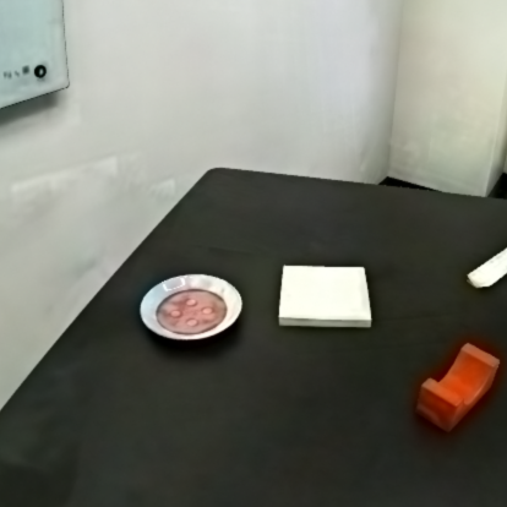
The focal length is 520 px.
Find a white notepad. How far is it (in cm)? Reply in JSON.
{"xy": [331, 296], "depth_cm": 45.0}
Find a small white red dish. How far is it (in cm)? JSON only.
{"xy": [208, 301], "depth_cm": 44.1}
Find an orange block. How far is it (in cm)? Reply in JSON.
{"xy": [461, 379], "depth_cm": 35.8}
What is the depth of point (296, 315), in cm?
42.6
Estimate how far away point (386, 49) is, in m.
2.076
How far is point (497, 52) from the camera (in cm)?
198.9
